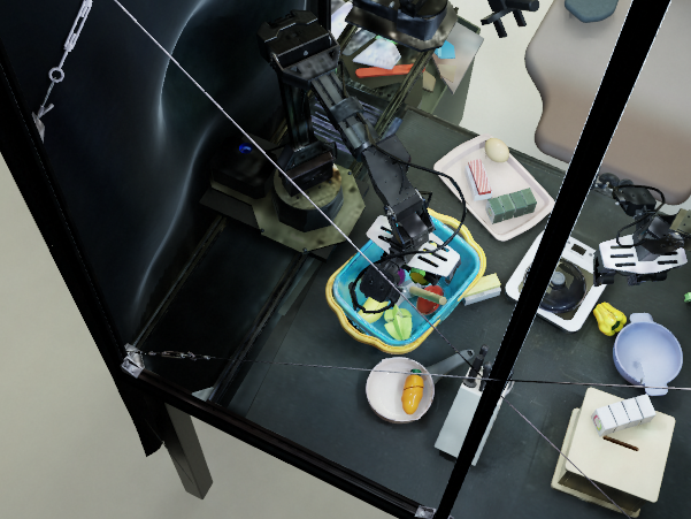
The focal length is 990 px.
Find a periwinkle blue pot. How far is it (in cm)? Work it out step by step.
Position in the image: (657, 366)
Edge pixels: (619, 332), (674, 377)
Apparent span = sqrt((674 - 619)**2 + (377 - 332)**2) = 71 px
True span ~ 12.0 cm
Distance from the camera = focal length * true span / apparent span = 990 * 12.0 / 71 = 167.3 cm
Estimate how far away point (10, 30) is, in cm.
104.6
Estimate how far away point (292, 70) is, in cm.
147.4
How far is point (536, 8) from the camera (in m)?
1.808
